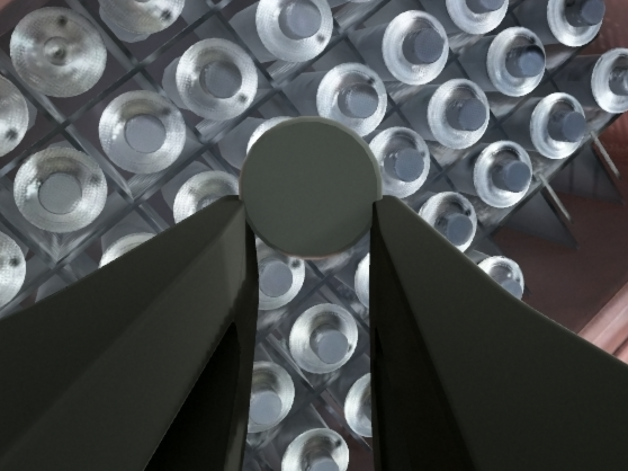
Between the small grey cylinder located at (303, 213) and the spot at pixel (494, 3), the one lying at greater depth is the spot at pixel (494, 3).
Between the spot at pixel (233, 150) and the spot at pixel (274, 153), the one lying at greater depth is the spot at pixel (233, 150).
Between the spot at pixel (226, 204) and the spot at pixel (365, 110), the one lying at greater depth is the spot at pixel (365, 110).
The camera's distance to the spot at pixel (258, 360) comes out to 12.0 inches.
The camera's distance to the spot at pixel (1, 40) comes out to 12.3 inches.
